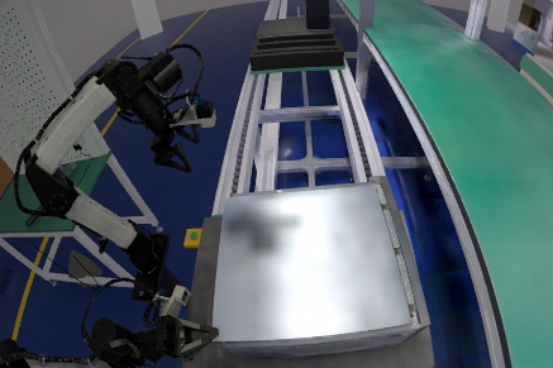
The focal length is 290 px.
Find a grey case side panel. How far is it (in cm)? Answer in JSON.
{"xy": [306, 243], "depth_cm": 57.0}
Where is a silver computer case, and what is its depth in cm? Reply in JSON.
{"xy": [267, 349], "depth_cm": 48.2}
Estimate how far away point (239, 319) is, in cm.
47.8
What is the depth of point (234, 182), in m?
1.109
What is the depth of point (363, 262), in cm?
53.4
